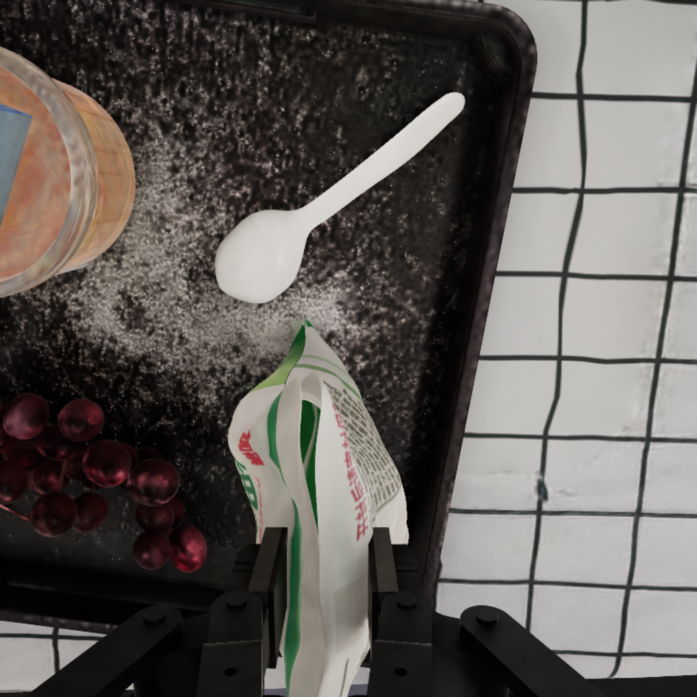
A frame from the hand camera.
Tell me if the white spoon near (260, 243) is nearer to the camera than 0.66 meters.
yes
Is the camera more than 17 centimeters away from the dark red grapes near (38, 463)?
yes
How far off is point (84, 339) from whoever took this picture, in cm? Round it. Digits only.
31
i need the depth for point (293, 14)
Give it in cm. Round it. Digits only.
27
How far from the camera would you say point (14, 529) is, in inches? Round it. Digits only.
13
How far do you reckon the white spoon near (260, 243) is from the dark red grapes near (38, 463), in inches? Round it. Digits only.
5
